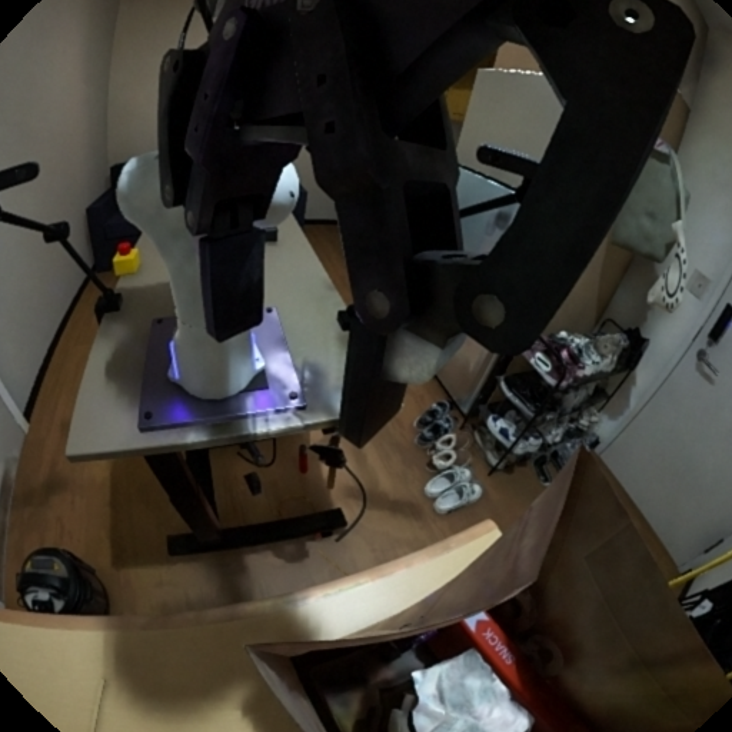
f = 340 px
[request] is pixel (100, 499) more distant from the lens than the shoe rack at (485, 413)
Reply YES or NO.
[reply] NO
[request] How much distance lies between the shoe rack at (485, 413) and the crumpled napkin at (446, 716), point to point? No need to be exact. Tell me briefly.
[reply] They're about 151 centimetres apart.
[request] At what distance from the camera does the crumpled napkin at (446, 716) appear? No need to be exact. Tell me briefly.
[reply] Looks like 14 centimetres.
[request] Estimate how far from the lens pixel (253, 272) is. No need to be exact. Tell me briefly.
[reply] Close to 11 centimetres.
[request] need distance pixel (644, 389) to pixel (320, 503)
No need to be exact. Tell me briefly.
[reply] ~172 centimetres
[request] Give me the depth of pixel (699, 336). No need to be exact. Tell me briefly.
[reply] I'd estimate 104 centimetres.
[request] From where this photo was taken, how far away is pixel (644, 389)? No need to be exact. Tell me briefly.
[reply] 138 centimetres or so.
[request] depth of pixel (701, 235)
No need to be exact. Tell me briefly.
[reply] I'd say 93 centimetres.
